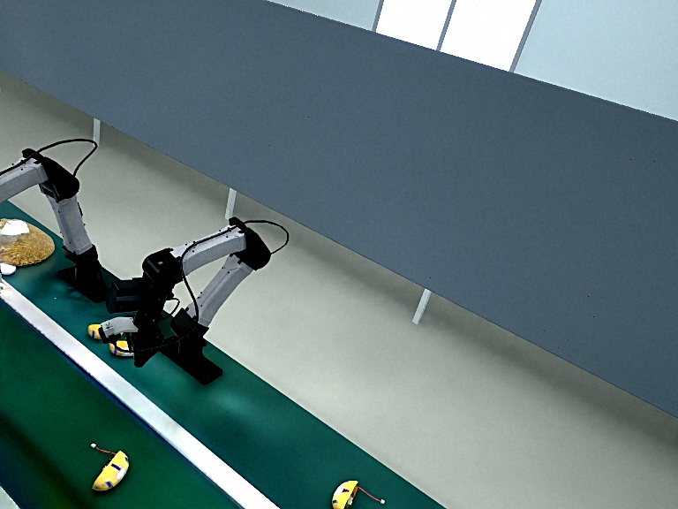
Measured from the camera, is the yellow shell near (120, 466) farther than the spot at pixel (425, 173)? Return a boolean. true
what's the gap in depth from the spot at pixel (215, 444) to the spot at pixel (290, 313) I'd say 1913 mm.
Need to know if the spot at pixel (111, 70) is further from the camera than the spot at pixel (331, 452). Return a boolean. false
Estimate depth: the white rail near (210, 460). Depth: 1074 mm.
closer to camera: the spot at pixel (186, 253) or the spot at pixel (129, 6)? It looks like the spot at pixel (129, 6) is nearer.
